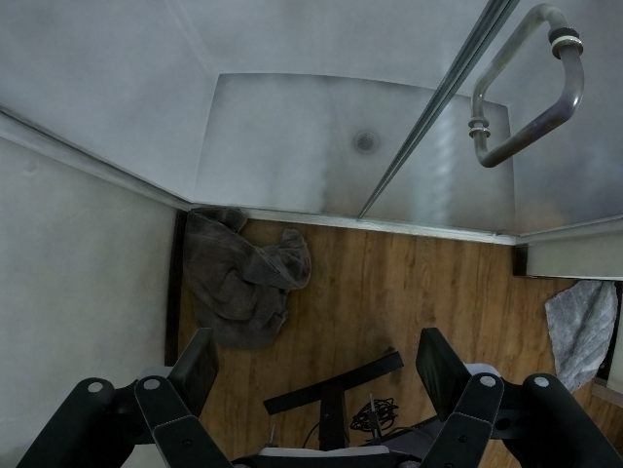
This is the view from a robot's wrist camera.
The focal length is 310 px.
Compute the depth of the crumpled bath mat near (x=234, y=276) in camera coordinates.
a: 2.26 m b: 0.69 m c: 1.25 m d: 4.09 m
c
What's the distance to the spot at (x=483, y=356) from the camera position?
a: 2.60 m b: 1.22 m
b
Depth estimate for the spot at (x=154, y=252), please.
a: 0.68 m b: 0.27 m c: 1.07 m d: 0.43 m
c
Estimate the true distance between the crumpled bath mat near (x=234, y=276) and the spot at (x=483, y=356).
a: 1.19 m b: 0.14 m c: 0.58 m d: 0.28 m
a
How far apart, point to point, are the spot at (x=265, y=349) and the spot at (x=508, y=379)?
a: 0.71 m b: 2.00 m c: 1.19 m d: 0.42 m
c
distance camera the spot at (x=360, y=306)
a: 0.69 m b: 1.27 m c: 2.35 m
b
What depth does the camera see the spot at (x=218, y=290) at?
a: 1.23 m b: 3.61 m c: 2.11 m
a
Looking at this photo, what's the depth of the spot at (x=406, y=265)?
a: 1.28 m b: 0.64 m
a
